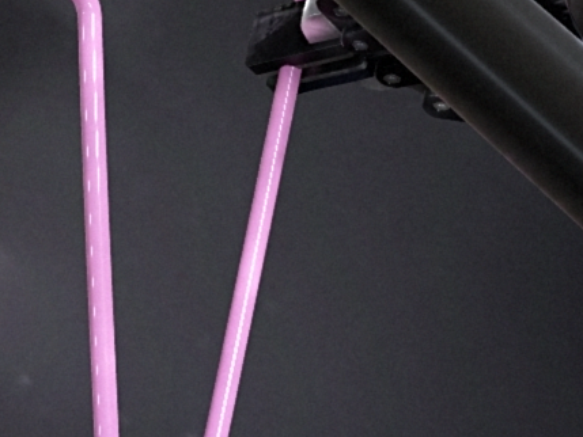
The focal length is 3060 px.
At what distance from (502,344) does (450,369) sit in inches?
1.15

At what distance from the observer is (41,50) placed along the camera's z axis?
1.573 metres

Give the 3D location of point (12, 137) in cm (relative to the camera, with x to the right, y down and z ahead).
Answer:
(-13.9, -4.0, 152.9)

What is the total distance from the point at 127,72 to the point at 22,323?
0.579 feet

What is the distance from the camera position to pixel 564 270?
57.65 inches

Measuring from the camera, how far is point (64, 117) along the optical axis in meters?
1.539

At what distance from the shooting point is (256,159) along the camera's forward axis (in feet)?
4.979

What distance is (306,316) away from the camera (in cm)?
144.5

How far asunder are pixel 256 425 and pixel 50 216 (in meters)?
0.167

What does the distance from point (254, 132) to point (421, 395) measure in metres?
0.189

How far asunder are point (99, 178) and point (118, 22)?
71.8cm

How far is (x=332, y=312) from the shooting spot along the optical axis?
56.96 inches

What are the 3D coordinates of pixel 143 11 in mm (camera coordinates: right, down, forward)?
(-77, -108, 1593)

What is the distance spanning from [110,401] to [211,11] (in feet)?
2.448

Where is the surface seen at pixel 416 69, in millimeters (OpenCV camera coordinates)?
(20, -23, 479)

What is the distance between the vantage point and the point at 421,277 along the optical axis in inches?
57.56

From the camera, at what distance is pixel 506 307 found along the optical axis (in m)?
1.448

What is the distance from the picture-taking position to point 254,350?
1.431 metres
